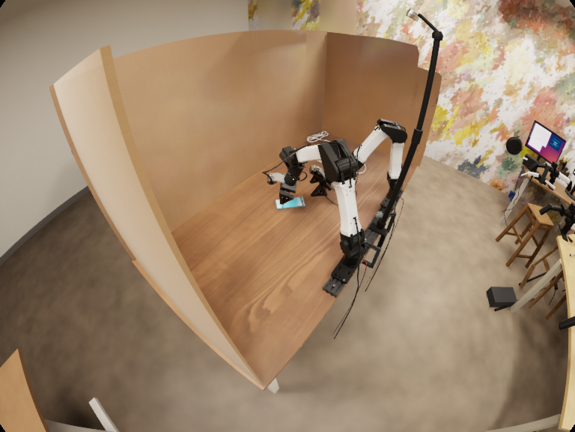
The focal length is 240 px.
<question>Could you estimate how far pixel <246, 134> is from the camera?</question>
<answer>1238 mm.</answer>
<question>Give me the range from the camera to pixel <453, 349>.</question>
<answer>1252 mm.</answer>
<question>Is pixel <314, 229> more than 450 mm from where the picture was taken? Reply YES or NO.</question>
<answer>YES.</answer>
